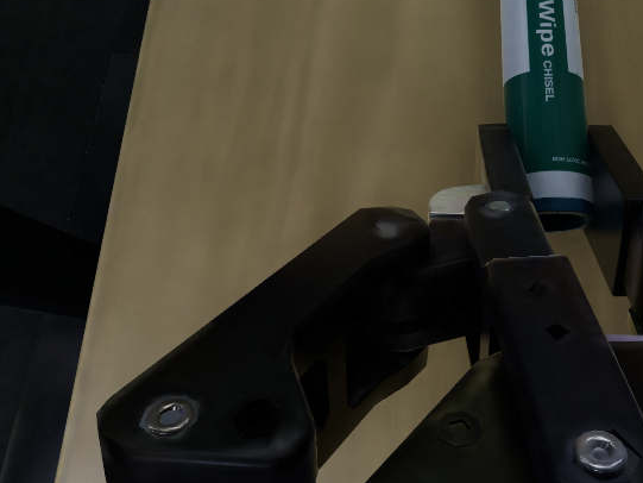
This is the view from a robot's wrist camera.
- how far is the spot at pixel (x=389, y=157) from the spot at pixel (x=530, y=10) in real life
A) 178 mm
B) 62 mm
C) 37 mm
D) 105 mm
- B
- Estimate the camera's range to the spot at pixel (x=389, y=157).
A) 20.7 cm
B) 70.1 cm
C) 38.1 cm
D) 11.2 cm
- A
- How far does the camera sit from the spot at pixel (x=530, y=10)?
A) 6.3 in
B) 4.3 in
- A
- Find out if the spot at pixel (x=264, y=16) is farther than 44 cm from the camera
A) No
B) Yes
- A
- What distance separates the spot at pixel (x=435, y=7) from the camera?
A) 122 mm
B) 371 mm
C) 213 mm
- C
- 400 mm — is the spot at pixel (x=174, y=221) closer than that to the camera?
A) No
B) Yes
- B
